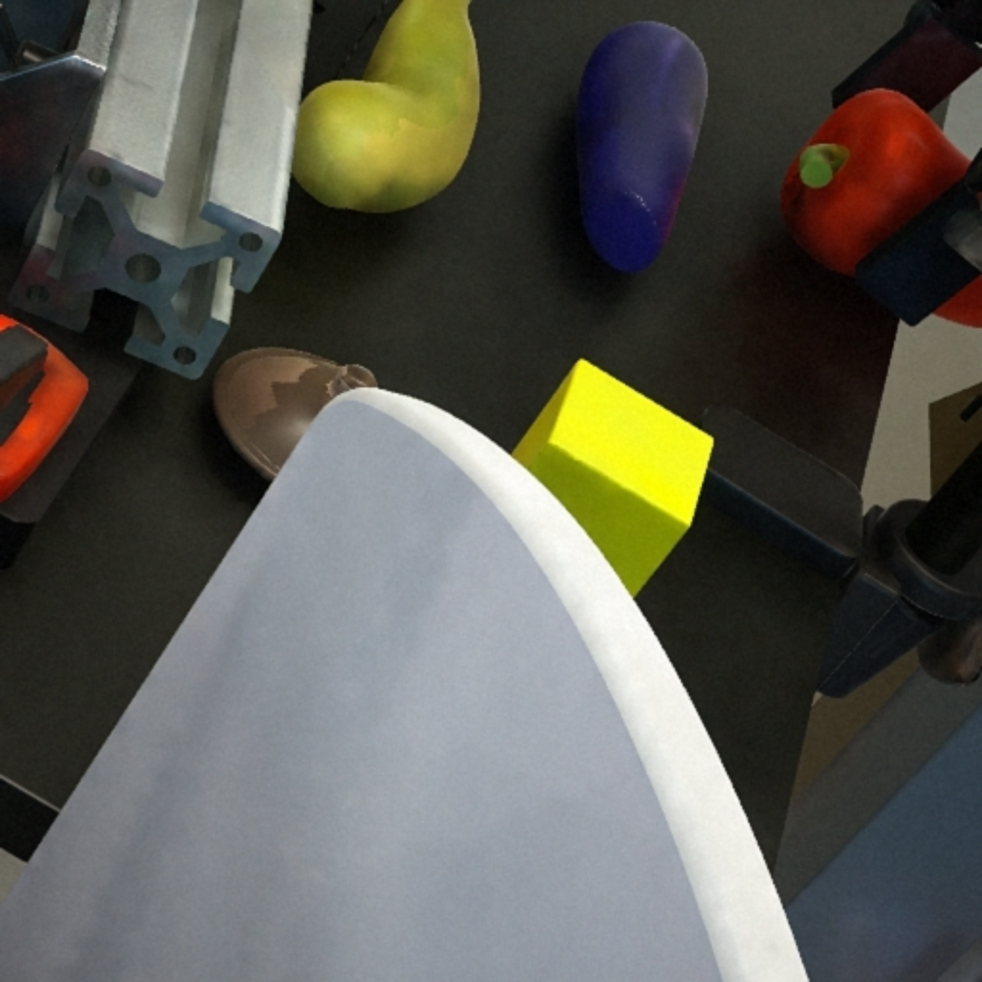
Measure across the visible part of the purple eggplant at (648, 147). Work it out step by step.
Actual span ≈ 3.0 cm
Opposite edges: (575, 131), (692, 158)
Apparent span = sqrt((692 - 575)^2 + (158 - 131)^2) = 120 px
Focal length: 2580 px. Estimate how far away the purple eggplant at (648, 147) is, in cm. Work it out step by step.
Distance from the camera = focal length * actual span / apparent span = 2580 * 3.0 / 120 = 64.5 cm
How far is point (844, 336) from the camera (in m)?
0.664
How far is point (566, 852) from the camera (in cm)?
26.6
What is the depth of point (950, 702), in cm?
101.9
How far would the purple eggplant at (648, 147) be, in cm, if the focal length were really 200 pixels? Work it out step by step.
Distance from the camera = focal length * actual span / apparent span = 200 * 3.0 / 120 = 5.0 cm
